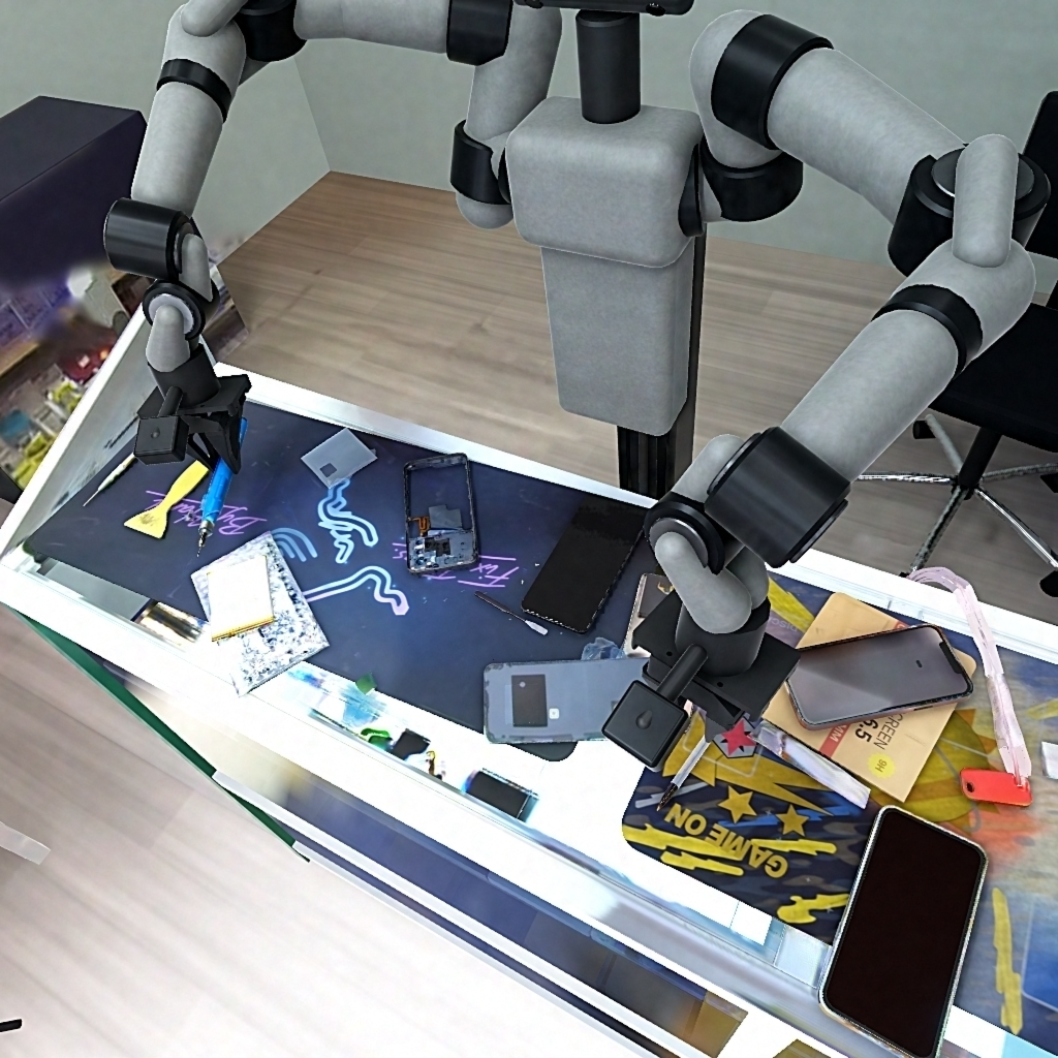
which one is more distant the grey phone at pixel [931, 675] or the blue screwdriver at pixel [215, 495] the blue screwdriver
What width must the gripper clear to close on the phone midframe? 7.7 cm
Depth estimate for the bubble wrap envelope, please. 78.6 cm
